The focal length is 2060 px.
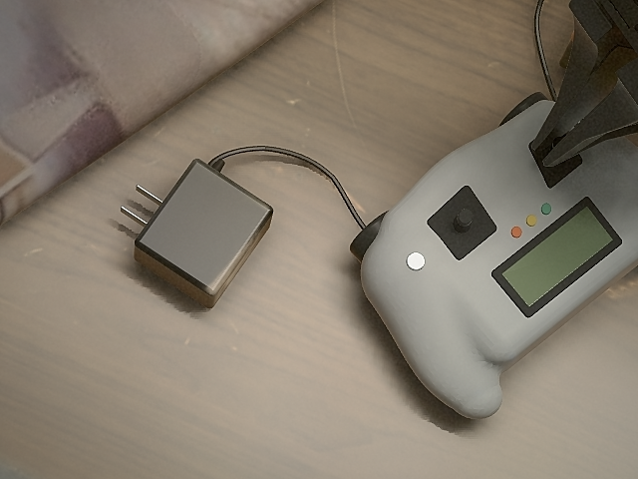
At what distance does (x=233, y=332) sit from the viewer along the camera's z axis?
0.959 m

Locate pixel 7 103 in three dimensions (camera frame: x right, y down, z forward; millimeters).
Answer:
(-143, -62, 944)

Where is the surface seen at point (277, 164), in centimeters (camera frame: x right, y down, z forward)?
(-2.0, -3.6, 98.5)

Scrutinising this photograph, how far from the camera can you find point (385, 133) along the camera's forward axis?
0.994 meters

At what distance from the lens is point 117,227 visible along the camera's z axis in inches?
38.11

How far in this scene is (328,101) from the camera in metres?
0.996

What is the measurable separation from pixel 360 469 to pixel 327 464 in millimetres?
15

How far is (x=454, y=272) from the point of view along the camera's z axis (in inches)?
36.70

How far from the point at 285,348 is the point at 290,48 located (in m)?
0.150

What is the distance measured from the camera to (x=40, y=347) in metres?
0.948

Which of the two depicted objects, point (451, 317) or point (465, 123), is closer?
point (451, 317)

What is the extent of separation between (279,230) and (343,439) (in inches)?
4.11

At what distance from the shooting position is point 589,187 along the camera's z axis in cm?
95.1

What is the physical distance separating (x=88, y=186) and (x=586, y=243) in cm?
23.5

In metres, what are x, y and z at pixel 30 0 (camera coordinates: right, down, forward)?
(-0.134, -0.111, 0.959)

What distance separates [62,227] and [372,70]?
6.67 inches

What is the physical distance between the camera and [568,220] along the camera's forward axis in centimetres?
94.4

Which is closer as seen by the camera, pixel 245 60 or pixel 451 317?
pixel 451 317

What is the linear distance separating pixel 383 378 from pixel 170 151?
14.8 cm

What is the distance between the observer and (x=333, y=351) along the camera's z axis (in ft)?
3.153

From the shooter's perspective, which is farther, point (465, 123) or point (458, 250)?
point (465, 123)
